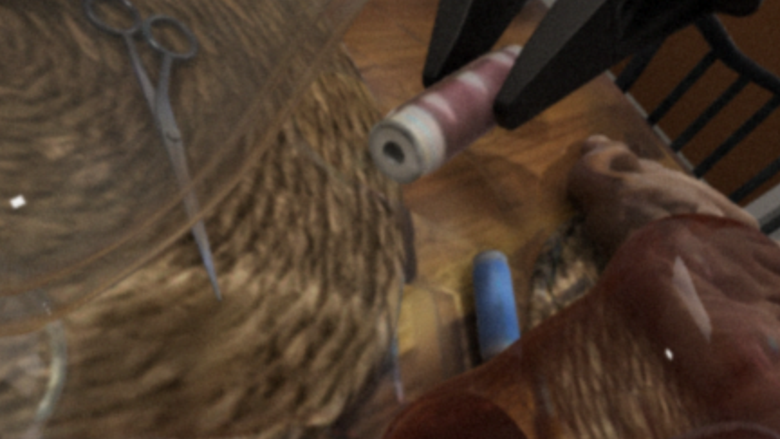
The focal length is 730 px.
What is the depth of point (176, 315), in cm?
22.8
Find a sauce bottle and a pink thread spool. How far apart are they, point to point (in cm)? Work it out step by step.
Sauce bottle: pixel (667, 380), depth ≈ 12.7 cm
Pink thread spool: pixel (430, 134), depth ≈ 15.8 cm
Gap in the image plane ≈ 6.0 cm
Depth gap = 15.8 - 12.7 = 3.1 cm
Total distance = √(gap in the image plane² + depth gap²) = √(6.0² + 3.1²) = 6.8 cm
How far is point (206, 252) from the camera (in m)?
0.245
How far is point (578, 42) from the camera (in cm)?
16.9
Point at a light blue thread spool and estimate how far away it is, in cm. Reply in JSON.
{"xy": [495, 282], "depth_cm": 31.0}
